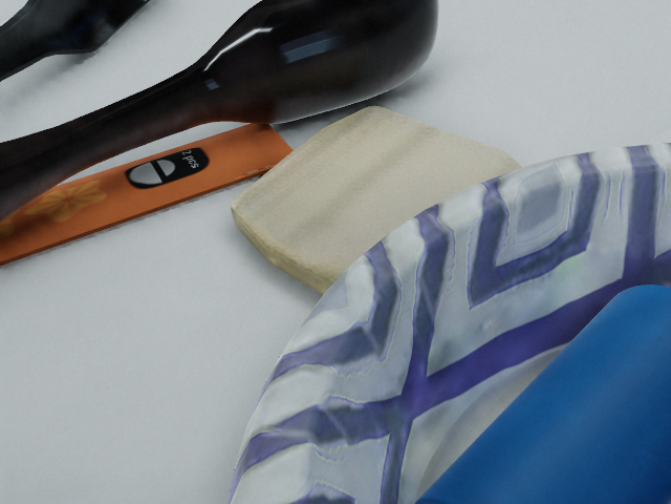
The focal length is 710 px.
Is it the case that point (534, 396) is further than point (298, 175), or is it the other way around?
point (298, 175)

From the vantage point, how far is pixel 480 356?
0.458ft

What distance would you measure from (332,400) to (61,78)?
211 mm

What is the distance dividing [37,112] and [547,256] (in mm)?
190

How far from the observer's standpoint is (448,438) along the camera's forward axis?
0.440 ft

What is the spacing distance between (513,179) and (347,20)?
0.097m

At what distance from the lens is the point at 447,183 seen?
19.3 centimetres

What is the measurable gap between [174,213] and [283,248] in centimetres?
4.3

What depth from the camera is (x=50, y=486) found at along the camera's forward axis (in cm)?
13.8

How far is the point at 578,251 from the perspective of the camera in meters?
0.141

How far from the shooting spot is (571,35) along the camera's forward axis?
270 mm

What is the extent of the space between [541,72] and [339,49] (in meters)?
0.080

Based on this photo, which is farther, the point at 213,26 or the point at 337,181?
the point at 213,26

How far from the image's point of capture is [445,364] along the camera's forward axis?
0.437 ft

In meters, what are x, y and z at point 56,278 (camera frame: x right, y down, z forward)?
(-0.073, 0.007, 0.184)

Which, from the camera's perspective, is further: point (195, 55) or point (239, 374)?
point (195, 55)

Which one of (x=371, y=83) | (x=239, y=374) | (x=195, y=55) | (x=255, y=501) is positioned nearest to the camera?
(x=255, y=501)

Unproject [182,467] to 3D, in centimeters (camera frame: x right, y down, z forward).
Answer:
(-3.0, 4.3, 14.0)

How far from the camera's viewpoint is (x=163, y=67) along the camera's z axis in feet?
0.886

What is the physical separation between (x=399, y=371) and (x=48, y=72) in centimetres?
21.2

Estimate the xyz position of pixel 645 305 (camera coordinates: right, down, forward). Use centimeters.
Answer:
(5.5, 0.9, 12.4)

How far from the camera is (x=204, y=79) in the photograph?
0.204 metres

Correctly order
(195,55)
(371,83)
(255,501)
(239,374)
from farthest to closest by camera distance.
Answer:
(195,55)
(371,83)
(239,374)
(255,501)
